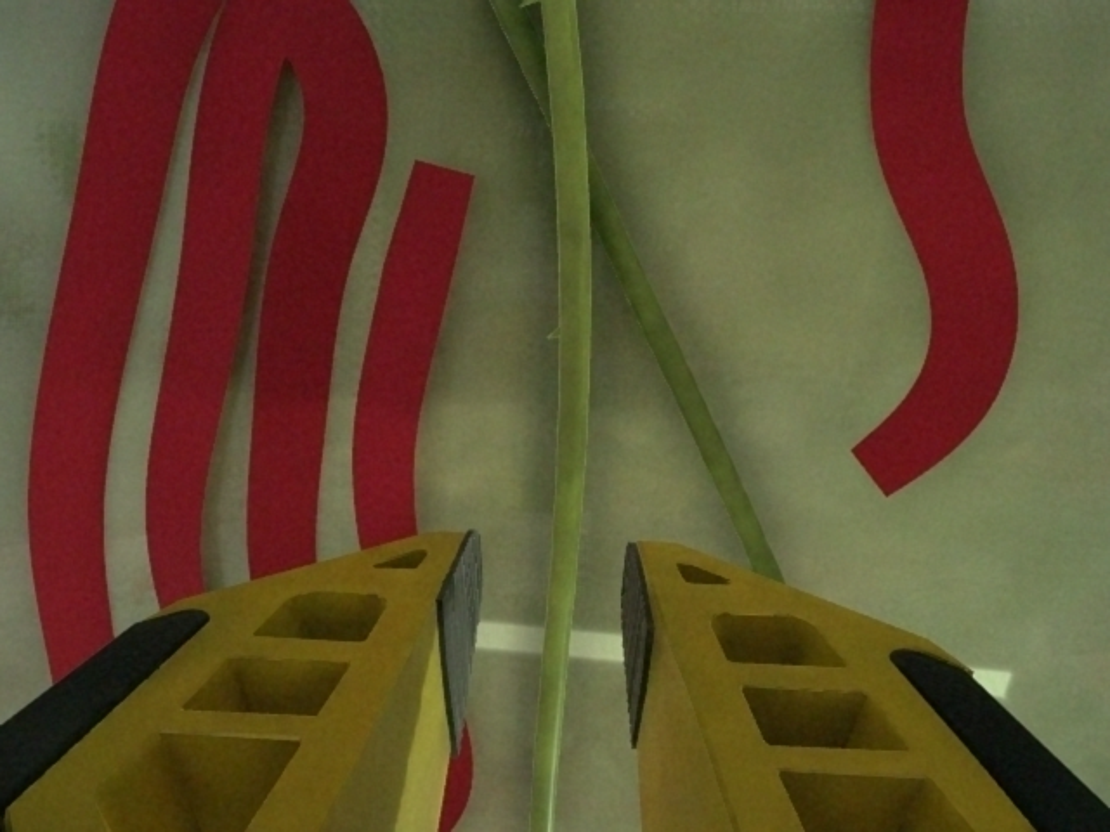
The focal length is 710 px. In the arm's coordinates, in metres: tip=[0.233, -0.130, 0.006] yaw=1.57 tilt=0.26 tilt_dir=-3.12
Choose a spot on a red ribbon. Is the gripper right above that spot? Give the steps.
Red ribbon: at (290, 387)
Going straight down, the gripper lands at: (560, 510)
Error right in the picture ≈ -0.046 m
Error up in the picture ≈ 0.016 m
Picture right, in the arm's axes = (cos(yaw), sin(yaw)) = (cos(1.57), sin(1.57)) = (0.001, 1.000)
Picture up, in the arm's axes = (-sin(yaw), cos(yaw)) = (-1.000, 0.001)
Move = error right × picture right + error up × picture up = -0.046 × (0.001, 1.000) + 0.016 × (-1.000, 0.001) = (-0.016, -0.046) m
Target = tip + move = (0.233, -0.130) + (-0.016, -0.046) = (0.217, -0.176) m
Length of the move = √((-0.016)² + (-0.046)²) = 0.049 m
Lined up (within 0.02 m)? 0.049 ≥ 0.02, so no
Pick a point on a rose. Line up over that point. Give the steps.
Rose: at (576, 255)
Going straight down, the gripper lands at: (560, 510)
Error right in the picture ≈ 0.000 m
Error up in the picture ≈ 0.040 m
Picture right, in the arm's axes = (cos(yaw), sin(yaw)) = (cos(1.57), sin(1.57)) = (0.001, 1.000)
Picture up, in the arm's axes = (-sin(yaw), cos(yaw)) = (-1.000, 0.001)
Move = error right × picture right + error up × picture up = 0.000 × (0.001, 1.000) + 0.040 × (-1.000, 0.001) = (-0.040, 0.000) m
Target = tip + move = (0.233, -0.130) + (-0.040, 0.000) = (0.193, -0.130) m
Length of the move = √((-0.040)² + 0.000²) = 0.040 m
Lined up before the move (within 0.02 m)? 0.040 ≥ 0.02, so no
